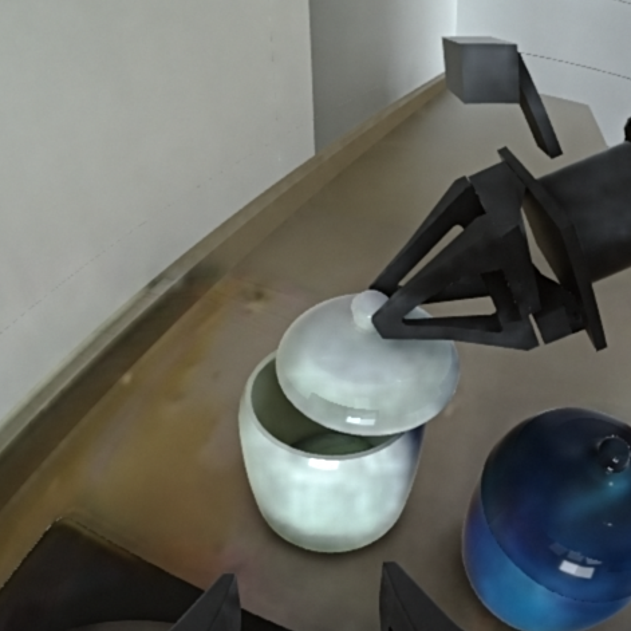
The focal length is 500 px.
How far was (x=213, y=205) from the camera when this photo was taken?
567mm

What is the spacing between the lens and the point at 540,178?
215 mm

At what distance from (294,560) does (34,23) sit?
42.6cm

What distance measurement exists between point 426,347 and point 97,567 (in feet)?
0.84

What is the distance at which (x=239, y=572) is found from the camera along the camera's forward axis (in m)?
0.29

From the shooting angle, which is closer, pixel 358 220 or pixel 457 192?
pixel 457 192

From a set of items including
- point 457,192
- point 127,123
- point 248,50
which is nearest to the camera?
point 457,192

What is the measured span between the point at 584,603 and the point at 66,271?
43.2 centimetres

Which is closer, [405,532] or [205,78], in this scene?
[405,532]

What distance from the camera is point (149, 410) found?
0.42 metres

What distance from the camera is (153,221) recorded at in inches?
18.69

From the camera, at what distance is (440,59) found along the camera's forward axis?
1.55 meters

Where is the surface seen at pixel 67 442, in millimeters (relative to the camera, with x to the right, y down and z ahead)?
(-215, 105, 386)

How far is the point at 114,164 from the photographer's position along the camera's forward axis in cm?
40.6

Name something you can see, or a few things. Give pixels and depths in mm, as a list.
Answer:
- dark blue container (507, 599): 233 mm

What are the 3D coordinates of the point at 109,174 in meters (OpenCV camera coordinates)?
(-0.177, -0.128, 0.403)

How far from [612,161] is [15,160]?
1.208ft

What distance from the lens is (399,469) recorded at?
0.27 metres
